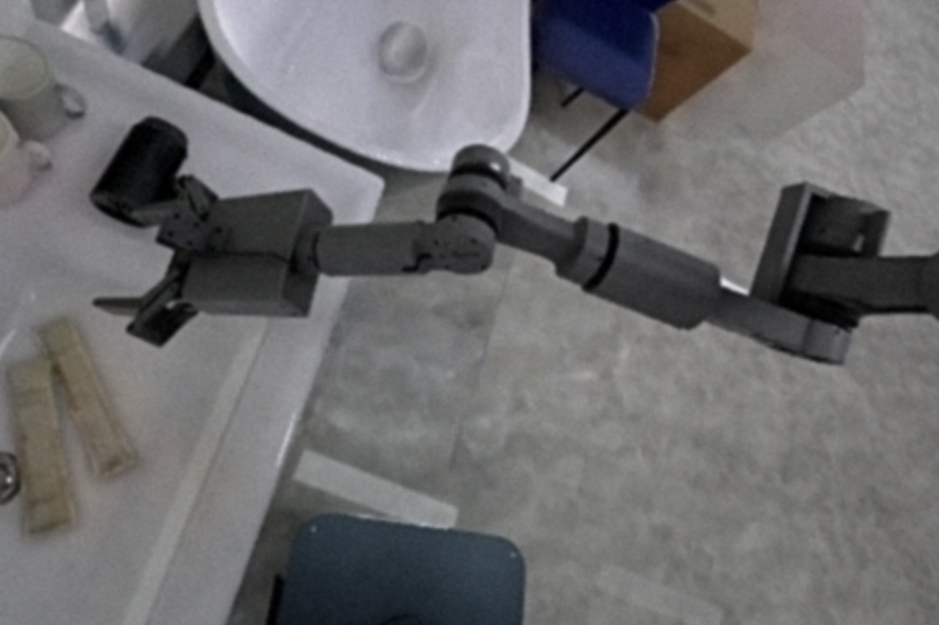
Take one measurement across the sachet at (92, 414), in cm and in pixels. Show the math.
Physical size ≈ 20.9 cm
Endpoints: (50, 321), (117, 470)
Size in the image = √((117 - 50)² + (470 - 321)²) = 163 px
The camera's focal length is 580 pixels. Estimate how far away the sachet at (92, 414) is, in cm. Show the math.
Depth = focal length · physical size / size in the image = 580 · 20.9 / 163 = 74.4 cm
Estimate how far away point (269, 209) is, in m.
0.461
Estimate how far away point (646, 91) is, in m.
1.665
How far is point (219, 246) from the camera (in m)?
0.457
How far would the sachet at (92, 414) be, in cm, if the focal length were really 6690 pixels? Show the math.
Depth = focal length · physical size / size in the image = 6690 · 20.9 / 163 = 857.8 cm
